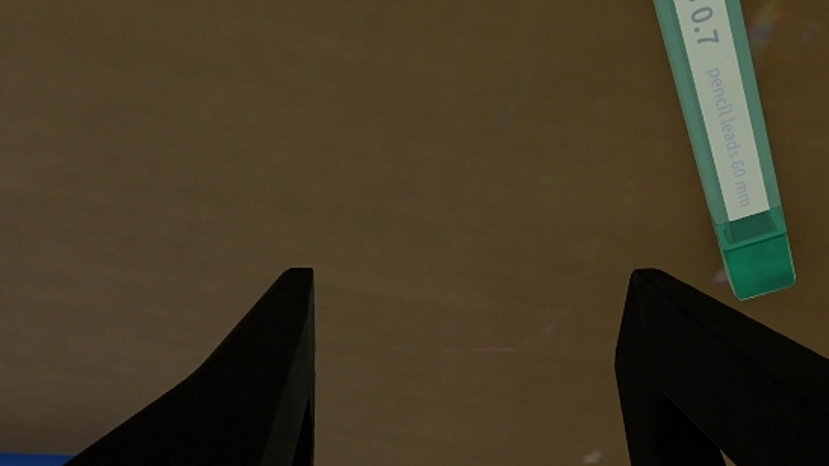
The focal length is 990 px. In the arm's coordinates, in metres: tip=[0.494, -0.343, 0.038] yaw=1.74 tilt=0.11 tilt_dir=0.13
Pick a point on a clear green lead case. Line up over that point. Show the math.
Clear green lead case: pixel (719, 117)
Where the gripper would land: (436, 68)
Error right in the image: about 0.043 m
Error up in the image: about -0.003 m
Image right, in the arm's axes = (cos(yaw), sin(yaw)) = (cos(1.74), sin(1.74)) = (-0.168, 0.986)
Image up, in the arm's axes = (-sin(yaw), cos(yaw)) = (-0.986, -0.168)
Move = error right * image right + error up * image up = 0.043 * (-0.168, 0.986) + (-0.003) * (-0.986, -0.168) = (-0.004, 0.043) m
Target = tip + move = (0.494, -0.343) + (-0.004, 0.043) = (0.490, -0.300) m
Length of the move = sqrt((-0.004)^2 + 0.043^2) = 0.043 m
Already lined up (within 0.02 m)? 0.043 >= 0.02, so no
